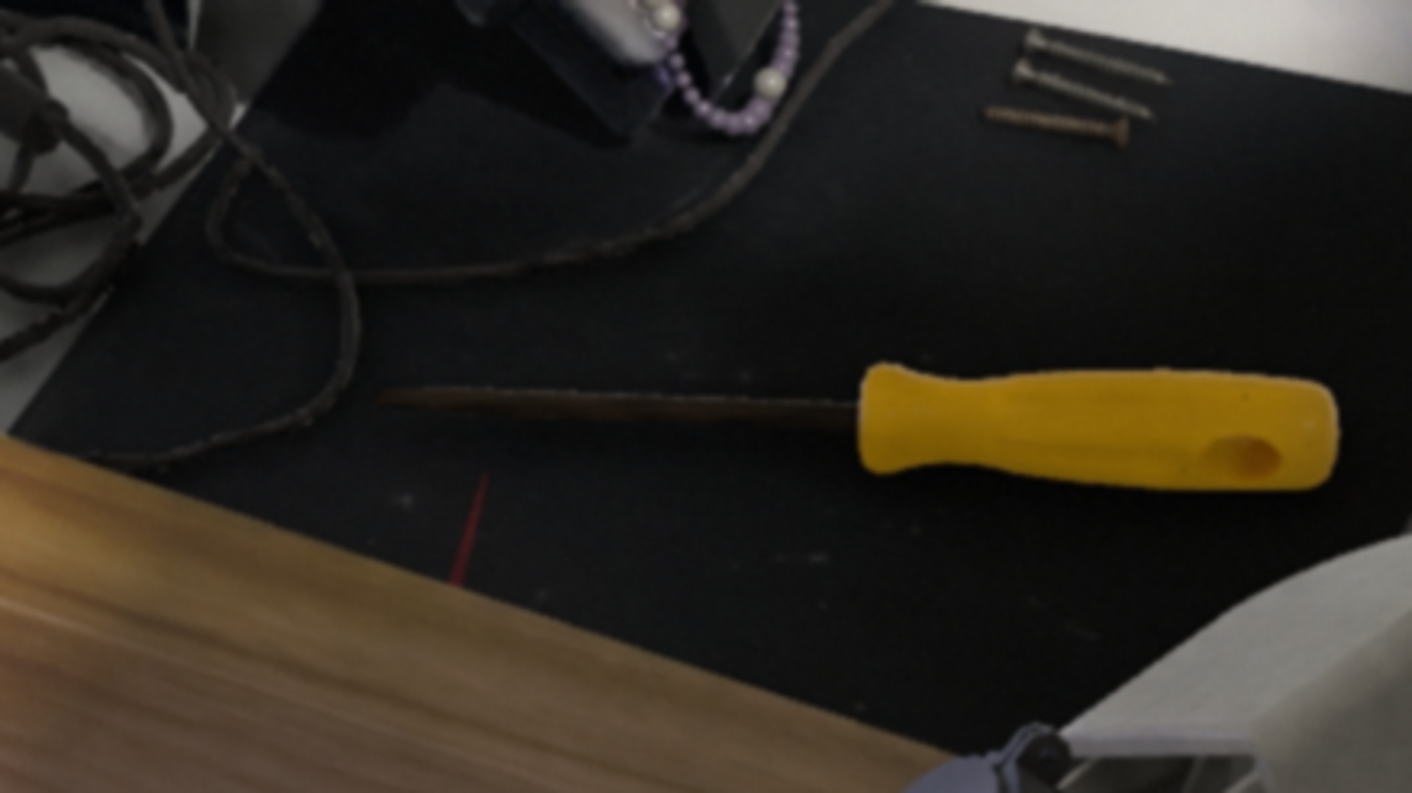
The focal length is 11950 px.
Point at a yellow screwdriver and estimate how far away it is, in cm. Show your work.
Location: (1184, 430)
Edges: (445, 415), (1337, 433)
Span in pixels = √((1337 − 445)² + (433 − 415)²) = 892 px
True span ≈ 20.1 cm
Depth = focal length × true span ÷ span in pixels = 11950 × 20.1 ÷ 892 = 269.3 cm
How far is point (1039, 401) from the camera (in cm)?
267.0
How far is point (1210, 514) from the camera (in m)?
2.67
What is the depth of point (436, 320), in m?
2.73
